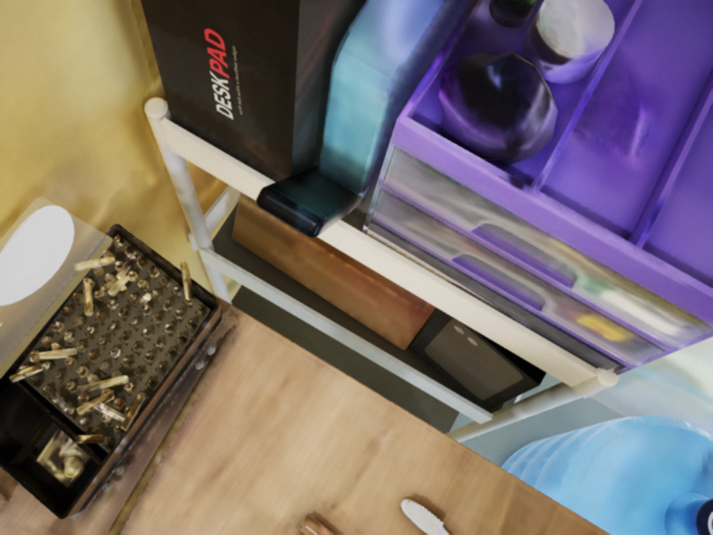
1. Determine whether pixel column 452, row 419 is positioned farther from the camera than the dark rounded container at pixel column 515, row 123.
Yes.
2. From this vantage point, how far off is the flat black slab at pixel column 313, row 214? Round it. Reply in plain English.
Looking through the camera, the flat black slab at pixel column 313, row 214 is about 18 inches away.
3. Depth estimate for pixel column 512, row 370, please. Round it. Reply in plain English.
The distance from the camera to pixel column 512, row 370 is 25 inches.
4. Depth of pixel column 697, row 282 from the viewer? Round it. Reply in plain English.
Pixel column 697, row 282 lies at roughly 15 inches from the camera.
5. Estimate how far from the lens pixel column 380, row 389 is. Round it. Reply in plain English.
The range from the camera to pixel column 380, row 389 is 42 inches.
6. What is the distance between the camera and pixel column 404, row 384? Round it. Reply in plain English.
Pixel column 404, row 384 appears at a camera distance of 42 inches.
